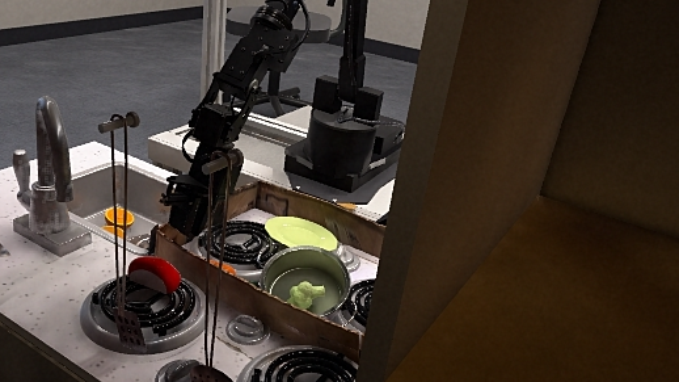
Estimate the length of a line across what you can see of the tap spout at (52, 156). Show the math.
Actual span ≈ 10.7 cm
Opposite edges: (48, 97), (56, 200)
Span in pixels = sqrt((56 - 48)^2 + (200 - 97)^2) = 103 px
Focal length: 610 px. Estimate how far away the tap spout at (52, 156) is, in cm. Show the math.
Depth = focal length * actual span / span in pixels = 610 * 10.7 / 103 = 63.4 cm
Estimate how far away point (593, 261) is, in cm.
50.0
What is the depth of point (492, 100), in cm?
34.0
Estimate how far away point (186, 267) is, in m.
0.67
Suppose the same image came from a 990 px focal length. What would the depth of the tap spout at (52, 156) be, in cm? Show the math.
Depth = focal length * actual span / span in pixels = 990 * 10.7 / 103 = 102.8 cm
